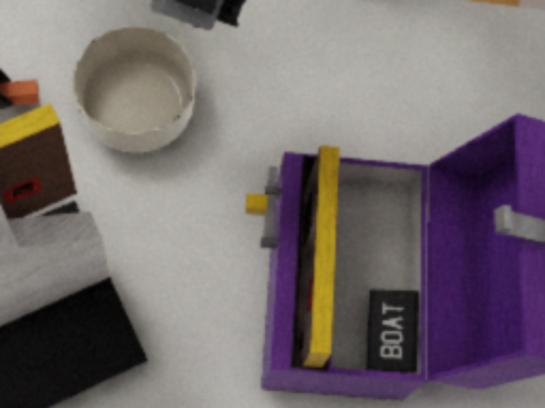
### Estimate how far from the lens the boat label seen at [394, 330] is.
The distance between the lens and the boat label seen at [394, 330] is 84.6 centimetres.

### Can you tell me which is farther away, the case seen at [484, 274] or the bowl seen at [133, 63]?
Of the case seen at [484, 274] and the bowl seen at [133, 63], the more distant from the viewpoint is the bowl.

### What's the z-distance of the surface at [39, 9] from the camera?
The depth of the surface at [39, 9] is 100.7 centimetres.

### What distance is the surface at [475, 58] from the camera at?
The camera sees the surface at [475, 58] at a depth of 103.3 centimetres.

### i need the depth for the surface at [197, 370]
The surface at [197, 370] sits 90.0 centimetres from the camera.

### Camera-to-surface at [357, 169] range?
In this image, the depth of the surface at [357, 169] is roughly 89.2 centimetres.

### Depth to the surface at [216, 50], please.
The surface at [216, 50] appears at a camera distance of 100.9 centimetres.

